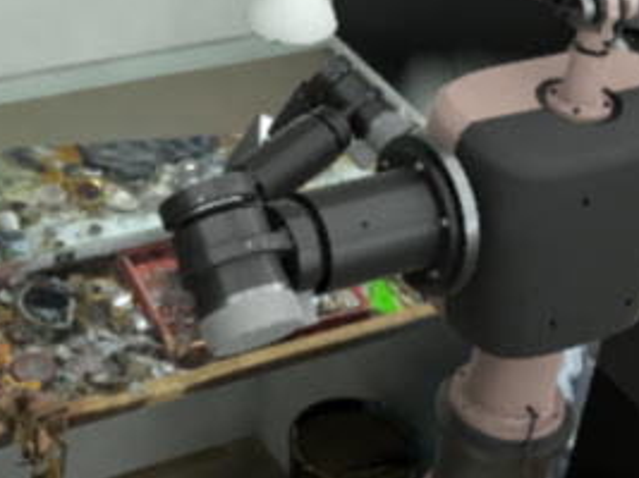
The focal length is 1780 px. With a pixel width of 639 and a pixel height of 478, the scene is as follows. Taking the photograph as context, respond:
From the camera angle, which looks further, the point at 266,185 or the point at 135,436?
the point at 135,436

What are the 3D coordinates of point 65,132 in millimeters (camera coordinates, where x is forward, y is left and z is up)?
(2519, 354, 148)

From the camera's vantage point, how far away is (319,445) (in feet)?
9.405

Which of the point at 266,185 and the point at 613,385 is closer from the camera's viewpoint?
the point at 266,185

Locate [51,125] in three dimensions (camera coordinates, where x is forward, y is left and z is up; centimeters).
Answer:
(252.9, 37.5, 15.9)

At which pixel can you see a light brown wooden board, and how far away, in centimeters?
(187, 385), 226.8 centimeters

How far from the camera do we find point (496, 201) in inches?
68.04

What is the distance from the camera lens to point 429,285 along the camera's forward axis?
5.867 feet

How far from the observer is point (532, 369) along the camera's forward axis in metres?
1.949

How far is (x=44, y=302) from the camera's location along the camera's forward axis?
228.2 cm

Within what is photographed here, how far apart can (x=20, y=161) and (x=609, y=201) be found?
3.153 feet

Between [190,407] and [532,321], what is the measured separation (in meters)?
1.564

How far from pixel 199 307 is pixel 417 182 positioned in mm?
255

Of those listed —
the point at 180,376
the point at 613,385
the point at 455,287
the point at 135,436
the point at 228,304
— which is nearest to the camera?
the point at 228,304

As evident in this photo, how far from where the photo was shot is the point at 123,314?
7.599ft

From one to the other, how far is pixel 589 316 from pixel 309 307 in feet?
1.135

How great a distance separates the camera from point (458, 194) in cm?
170.8

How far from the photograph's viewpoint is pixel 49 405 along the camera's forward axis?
2134mm
